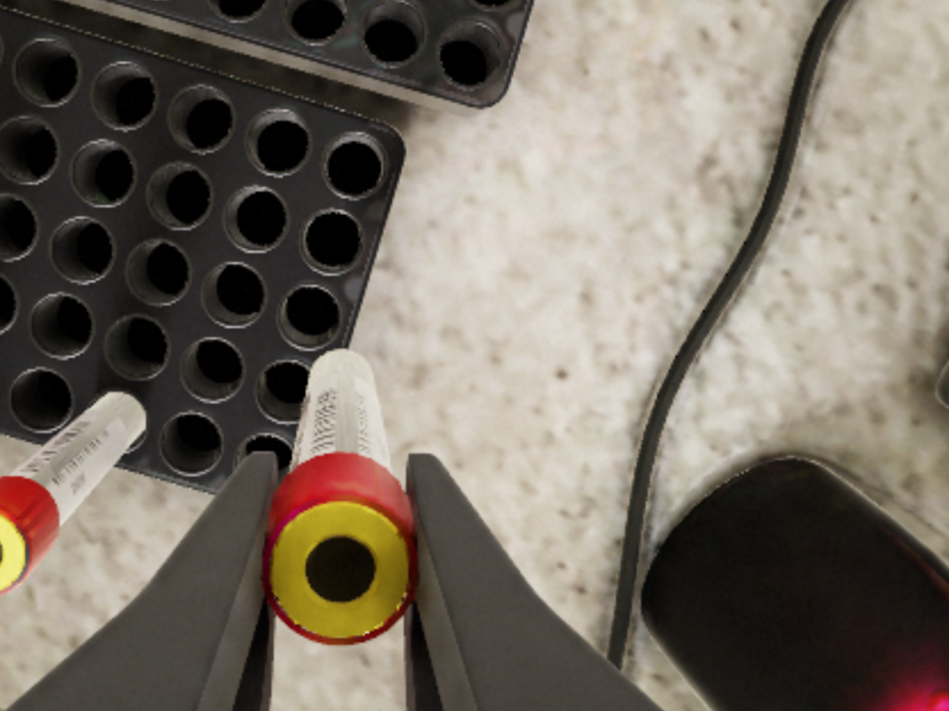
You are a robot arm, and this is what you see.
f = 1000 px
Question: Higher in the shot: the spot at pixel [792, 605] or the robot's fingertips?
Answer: The robot's fingertips.

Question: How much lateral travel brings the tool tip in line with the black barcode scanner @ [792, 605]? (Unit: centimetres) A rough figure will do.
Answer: right: 10

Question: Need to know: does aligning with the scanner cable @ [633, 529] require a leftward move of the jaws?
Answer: Nope.

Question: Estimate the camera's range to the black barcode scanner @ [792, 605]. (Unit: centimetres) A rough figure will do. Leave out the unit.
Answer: 23

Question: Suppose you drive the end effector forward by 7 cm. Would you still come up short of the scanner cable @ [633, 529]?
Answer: Yep.

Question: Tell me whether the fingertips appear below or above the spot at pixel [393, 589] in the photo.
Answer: Above.

